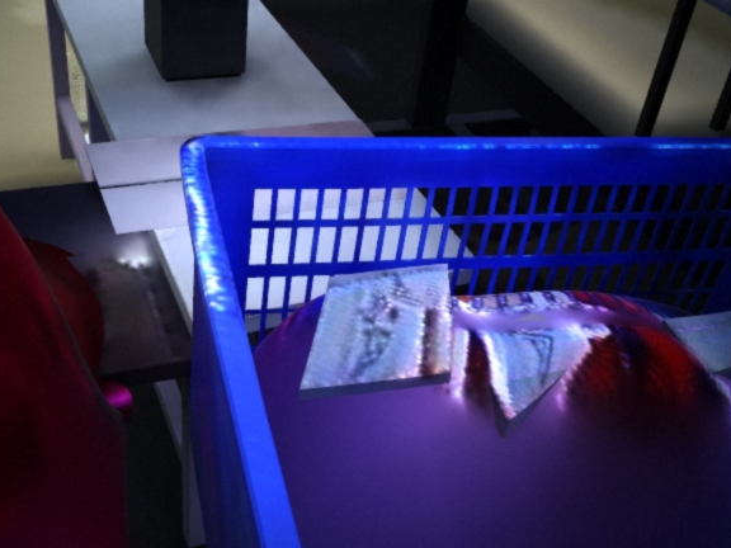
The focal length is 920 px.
Query: From where this photo was taken, how far away is the blue plastic basket at (223, 384)?
Result: I'd estimate 47.9 centimeters.
Query: Distance of the spot at (20, 130) from the lens?
Result: Depth: 190.0 centimeters.
Query: Nearer to camera: the spot at (410, 273), or the spot at (197, 28)?
Result: That's the spot at (410, 273).
Query: Of the spot at (130, 302) and the spot at (716, 187), which has the smaller depth?
Result: It's the spot at (130, 302).
Query: Guess how far the spot at (689, 14) is from the lens.
Result: Depth: 199.6 centimeters.
Query: How far does the camera sit from the spot at (163, 136)?
Result: I'd estimate 106.6 centimeters.
Query: For the log: distance between the spot at (163, 136) and the blue plastic basket at (223, 384)?
Result: I get 64.7 centimeters.
